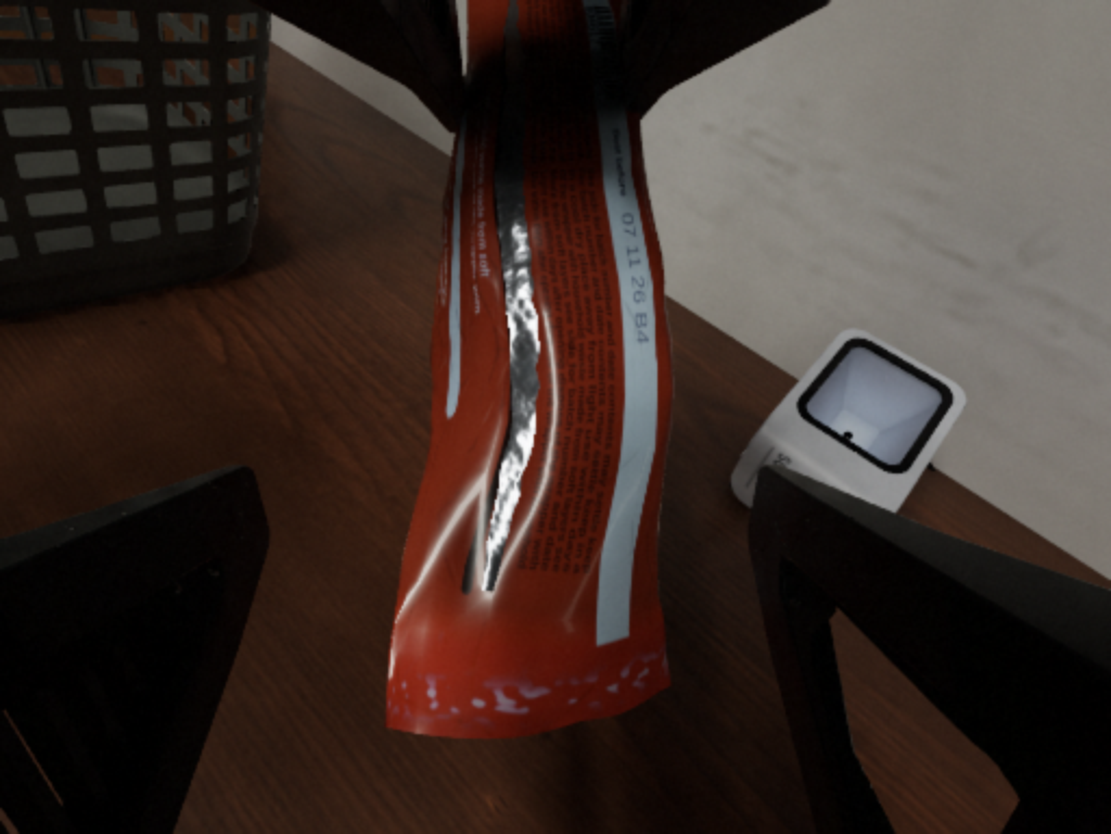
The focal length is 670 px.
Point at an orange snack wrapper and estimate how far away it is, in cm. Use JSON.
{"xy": [484, 622], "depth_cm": 10.9}
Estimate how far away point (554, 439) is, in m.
0.115
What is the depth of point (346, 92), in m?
0.785
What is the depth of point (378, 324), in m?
0.483
